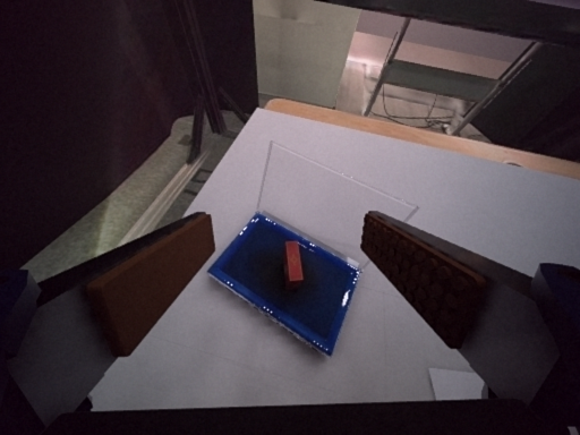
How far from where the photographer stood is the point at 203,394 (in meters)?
0.14

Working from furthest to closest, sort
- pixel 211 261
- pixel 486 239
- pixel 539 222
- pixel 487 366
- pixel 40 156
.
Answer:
1. pixel 40 156
2. pixel 539 222
3. pixel 486 239
4. pixel 211 261
5. pixel 487 366

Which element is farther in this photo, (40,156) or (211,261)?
(40,156)

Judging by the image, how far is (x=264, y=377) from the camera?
0.14 meters

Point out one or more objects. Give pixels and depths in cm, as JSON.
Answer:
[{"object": "small red box", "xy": [290, 257], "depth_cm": 13.8}]

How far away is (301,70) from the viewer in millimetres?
1349

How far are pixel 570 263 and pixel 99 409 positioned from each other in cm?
52.8

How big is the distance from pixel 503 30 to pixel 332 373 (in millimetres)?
1474

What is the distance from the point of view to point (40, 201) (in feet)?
2.14

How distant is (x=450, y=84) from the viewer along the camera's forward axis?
1155 mm

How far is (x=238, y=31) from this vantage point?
0.84 metres

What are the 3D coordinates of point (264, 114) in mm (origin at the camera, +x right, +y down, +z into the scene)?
(-51, -206, 348)

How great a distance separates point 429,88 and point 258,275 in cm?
172.1

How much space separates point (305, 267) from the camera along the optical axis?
178 mm

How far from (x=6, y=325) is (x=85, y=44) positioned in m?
1.18

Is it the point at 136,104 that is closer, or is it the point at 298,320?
the point at 298,320

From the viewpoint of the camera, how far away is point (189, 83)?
1.10m

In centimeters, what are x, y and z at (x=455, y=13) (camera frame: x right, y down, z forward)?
(73.5, -90.5, 76.6)
